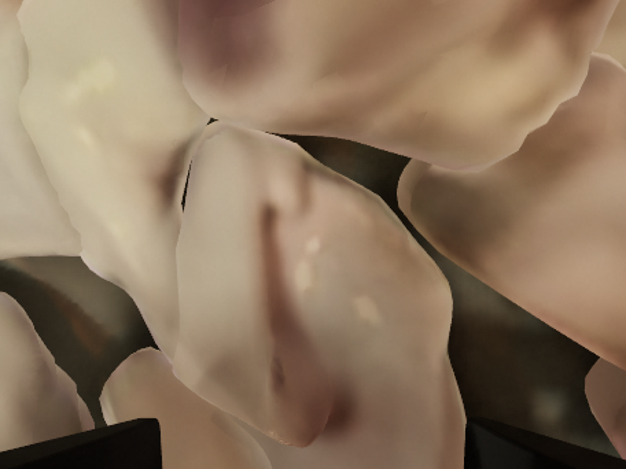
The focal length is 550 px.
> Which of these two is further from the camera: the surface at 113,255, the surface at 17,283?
The surface at 17,283
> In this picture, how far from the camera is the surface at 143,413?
9.5 centimetres
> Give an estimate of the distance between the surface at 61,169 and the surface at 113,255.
1.6 centimetres
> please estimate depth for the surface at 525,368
9.0 centimetres
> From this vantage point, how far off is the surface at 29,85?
8.8 centimetres
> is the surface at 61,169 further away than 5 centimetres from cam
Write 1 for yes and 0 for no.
1
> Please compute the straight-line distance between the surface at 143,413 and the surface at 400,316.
4.7 centimetres
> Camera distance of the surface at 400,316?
8.2 centimetres
